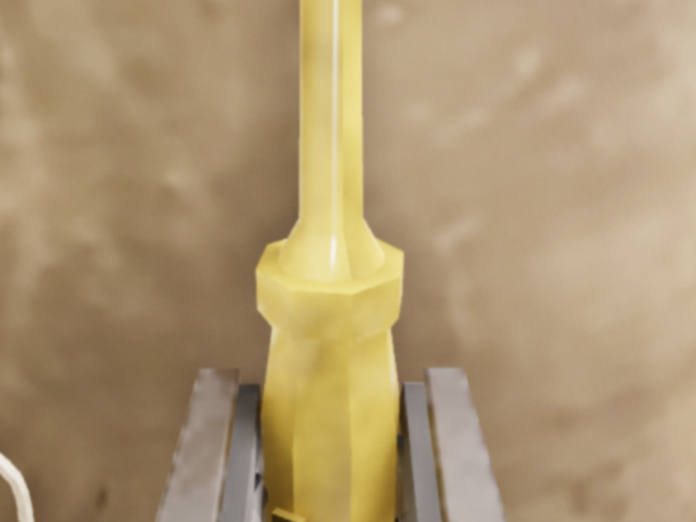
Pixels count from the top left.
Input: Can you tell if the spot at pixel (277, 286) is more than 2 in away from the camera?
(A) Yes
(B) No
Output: A
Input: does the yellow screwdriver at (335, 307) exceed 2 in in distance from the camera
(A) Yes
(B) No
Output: A
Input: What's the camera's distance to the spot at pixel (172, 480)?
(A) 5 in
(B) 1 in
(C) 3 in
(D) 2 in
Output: C
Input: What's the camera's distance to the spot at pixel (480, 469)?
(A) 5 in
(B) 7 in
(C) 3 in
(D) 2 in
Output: C
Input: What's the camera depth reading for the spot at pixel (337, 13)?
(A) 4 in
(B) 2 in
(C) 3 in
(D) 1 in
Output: C
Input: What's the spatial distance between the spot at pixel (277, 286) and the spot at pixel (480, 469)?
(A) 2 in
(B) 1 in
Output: B
